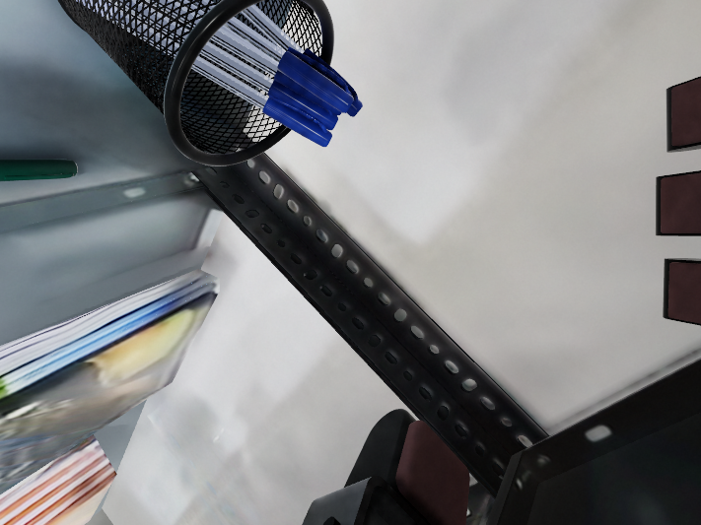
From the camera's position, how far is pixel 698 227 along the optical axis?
161 mm

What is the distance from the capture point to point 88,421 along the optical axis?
0.444 metres

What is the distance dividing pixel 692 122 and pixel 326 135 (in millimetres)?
163

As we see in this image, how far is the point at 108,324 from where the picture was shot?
1.187 feet

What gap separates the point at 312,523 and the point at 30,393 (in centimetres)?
32.7

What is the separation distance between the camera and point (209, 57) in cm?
21.1

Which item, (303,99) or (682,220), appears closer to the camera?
(682,220)

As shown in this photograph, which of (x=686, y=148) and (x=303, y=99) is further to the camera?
(x=303, y=99)

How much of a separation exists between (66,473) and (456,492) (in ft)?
2.119

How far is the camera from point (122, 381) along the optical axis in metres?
0.433

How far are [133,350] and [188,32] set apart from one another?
32.1 cm

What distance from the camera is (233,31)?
0.195 metres

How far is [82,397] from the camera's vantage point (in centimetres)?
39.2

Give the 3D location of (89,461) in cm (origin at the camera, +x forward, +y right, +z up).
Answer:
(58.7, -35.4, -27.0)

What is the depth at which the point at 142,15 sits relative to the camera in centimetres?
16.7

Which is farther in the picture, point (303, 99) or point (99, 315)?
point (99, 315)

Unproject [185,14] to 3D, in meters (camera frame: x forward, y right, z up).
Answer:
(0.160, -0.062, 0.094)
